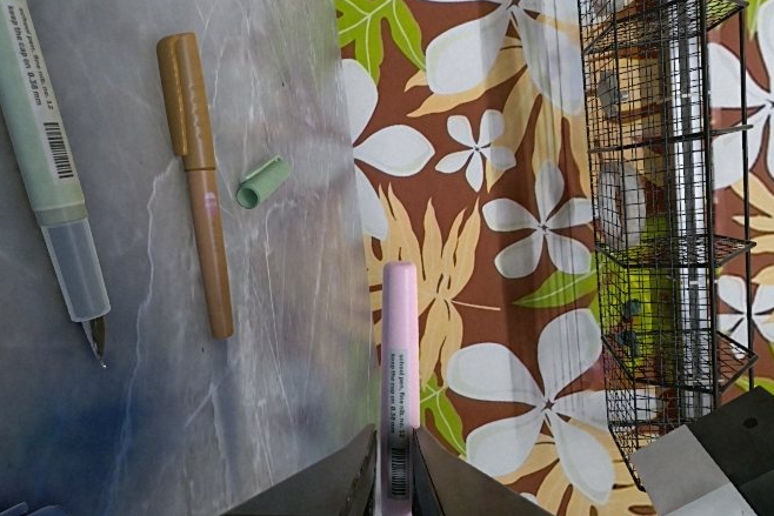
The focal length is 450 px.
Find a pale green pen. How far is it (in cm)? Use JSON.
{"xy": [79, 282], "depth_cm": 12.6}
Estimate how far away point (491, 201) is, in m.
0.555
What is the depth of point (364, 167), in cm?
56.5
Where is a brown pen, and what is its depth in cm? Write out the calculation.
Pixel: (179, 109)
Edges: (174, 34), (197, 170)
Size in pixels = √((197 - 174)² + (170 - 34)²) = 138 px
True size ≈ 5.6 cm
Depth = focal length × true size / size in pixels = 450 × 5.6 / 138 = 18.3 cm
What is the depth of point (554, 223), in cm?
54.9
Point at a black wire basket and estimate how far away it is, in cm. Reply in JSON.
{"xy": [715, 390], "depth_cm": 37.8}
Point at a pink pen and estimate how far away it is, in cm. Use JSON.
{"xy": [404, 330], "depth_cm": 12.6}
